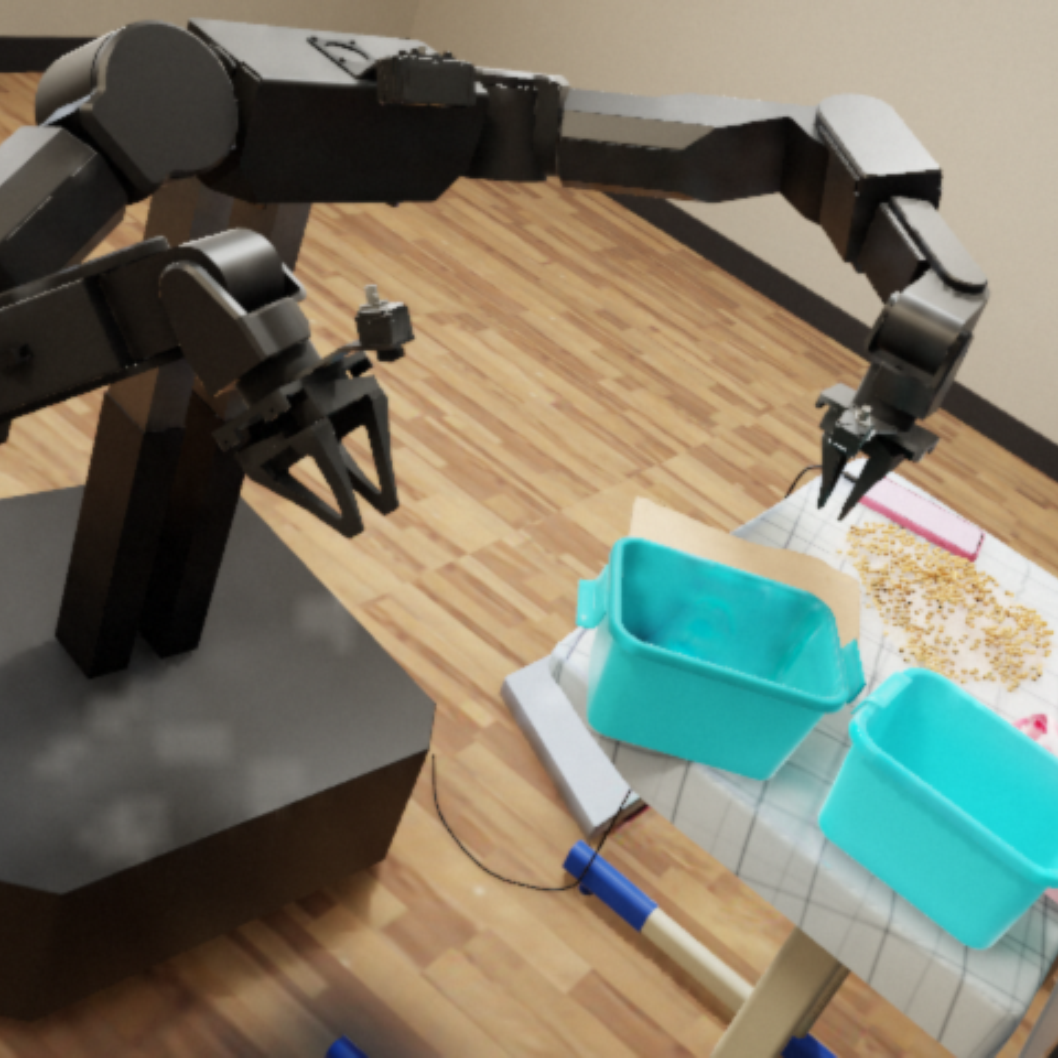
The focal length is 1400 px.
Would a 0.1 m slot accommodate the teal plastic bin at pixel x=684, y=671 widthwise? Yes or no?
No

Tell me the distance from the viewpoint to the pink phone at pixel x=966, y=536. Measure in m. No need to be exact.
1.6 m

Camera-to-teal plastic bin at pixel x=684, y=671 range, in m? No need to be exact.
1.0 m

